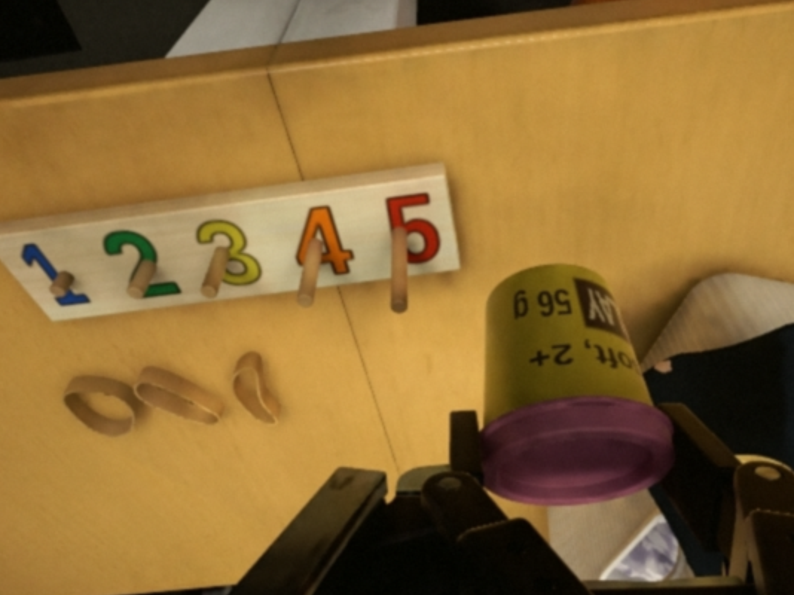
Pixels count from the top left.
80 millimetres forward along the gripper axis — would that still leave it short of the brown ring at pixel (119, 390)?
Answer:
yes
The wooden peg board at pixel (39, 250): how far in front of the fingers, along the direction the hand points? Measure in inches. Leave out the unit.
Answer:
5.3
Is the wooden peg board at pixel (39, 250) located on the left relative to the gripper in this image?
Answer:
yes
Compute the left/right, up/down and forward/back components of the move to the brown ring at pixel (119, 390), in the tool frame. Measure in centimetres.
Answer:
left by 23.1, then down by 5.7, then forward by 19.0
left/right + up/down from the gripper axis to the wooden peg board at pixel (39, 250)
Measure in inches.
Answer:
left by 8.8, then up by 1.4
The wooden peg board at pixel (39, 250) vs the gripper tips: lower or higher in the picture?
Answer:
higher
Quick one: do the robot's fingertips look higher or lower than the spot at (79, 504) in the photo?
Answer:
higher
